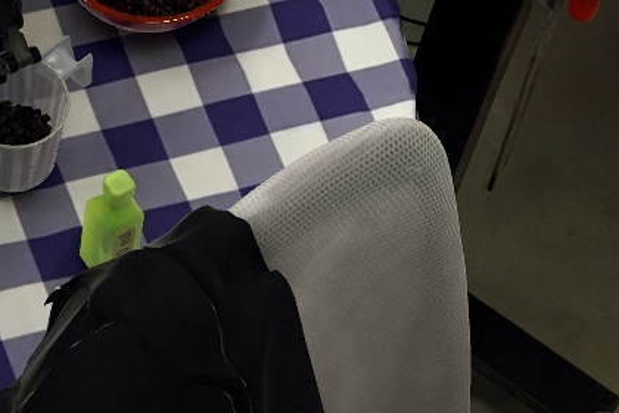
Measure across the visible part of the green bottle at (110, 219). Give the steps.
Physical size ≈ 4.4 cm
Edge pixels: (84, 216), (142, 223)
Size in pixels = √((142 - 84)² + (223 - 216)²) = 58 px
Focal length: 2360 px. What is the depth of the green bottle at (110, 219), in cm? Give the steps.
Distance from the camera = focal length · physical size / size in pixels = 2360 · 4.4 / 58 = 179.0 cm
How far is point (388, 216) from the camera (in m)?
1.551
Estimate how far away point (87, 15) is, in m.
1.930
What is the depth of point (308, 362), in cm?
152.0
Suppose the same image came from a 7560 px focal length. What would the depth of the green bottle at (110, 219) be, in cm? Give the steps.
Distance from the camera = focal length · physical size / size in pixels = 7560 · 4.4 / 58 = 573.5 cm
